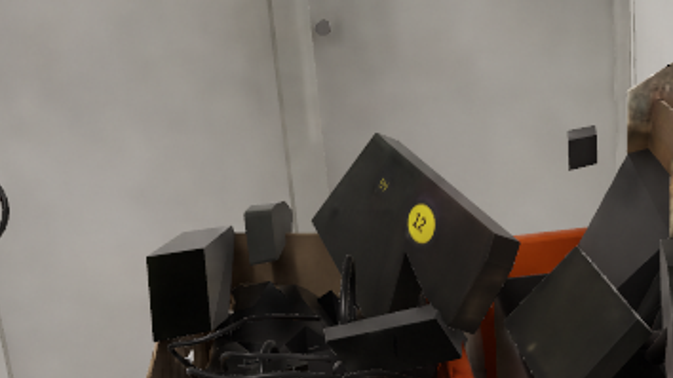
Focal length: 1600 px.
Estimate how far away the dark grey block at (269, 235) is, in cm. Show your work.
Physical span ≈ 4.6 cm
Opposite edges: (266, 203), (273, 260)
Span in pixels = √((273 − 266)² + (260 − 203)²) = 57 px
Depth = focal length × physical span / span in pixels = 1600 × 4.6 / 57 = 129.1 cm
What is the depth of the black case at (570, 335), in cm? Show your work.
Physical span ≈ 7.8 cm
Opposite edges: (532, 374), (616, 290)
Span in pixels = √((616 − 532)² + (374 − 290)²) = 119 px
Depth = focal length × physical span / span in pixels = 1600 × 7.8 / 119 = 104.9 cm
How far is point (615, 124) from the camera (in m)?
1.99
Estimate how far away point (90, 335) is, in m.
2.10
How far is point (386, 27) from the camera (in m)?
1.93
